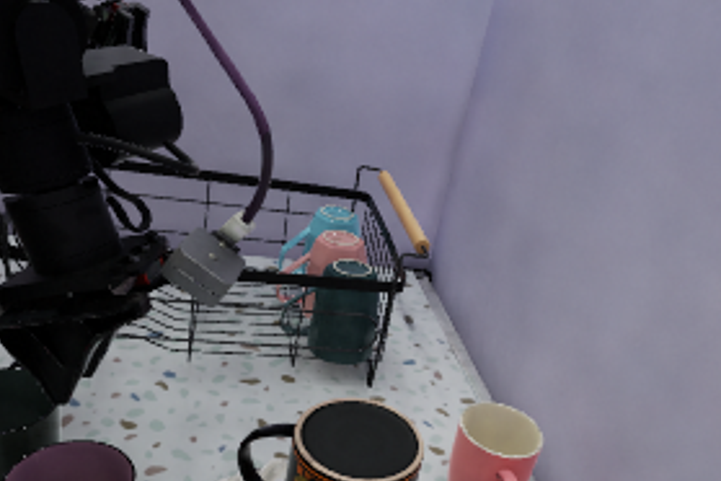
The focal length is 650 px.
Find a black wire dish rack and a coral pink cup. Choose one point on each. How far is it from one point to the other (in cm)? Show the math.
Black wire dish rack: at (394, 195), depth ~ 87.0 cm
Coral pink cup: at (492, 471), depth ~ 59.4 cm
Gap in the image plane ~ 31.5 cm
Depth gap = 87.0 - 59.4 = 27.6 cm
Straight-line distance = sqrt(gap in the image plane**2 + depth gap**2) = sqrt(31.5**2 + 27.6**2) = 41.9 cm
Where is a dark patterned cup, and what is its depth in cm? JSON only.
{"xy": [347, 461], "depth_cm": 47.8}
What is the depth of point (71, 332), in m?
0.44
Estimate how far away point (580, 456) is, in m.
0.67
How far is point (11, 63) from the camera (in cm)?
34.7
